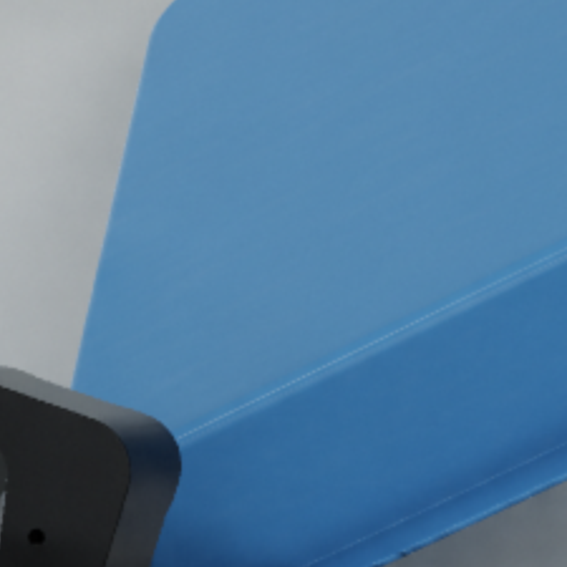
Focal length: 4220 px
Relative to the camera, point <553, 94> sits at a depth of eight hundred seventy-eight millimetres.
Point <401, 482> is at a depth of eight hundred forty-three millimetres.
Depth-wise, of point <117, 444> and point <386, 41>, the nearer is point <117, 444>.
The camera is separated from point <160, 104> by nine hundred ninety-seven millimetres.
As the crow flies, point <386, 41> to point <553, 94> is eighty-one millimetres.
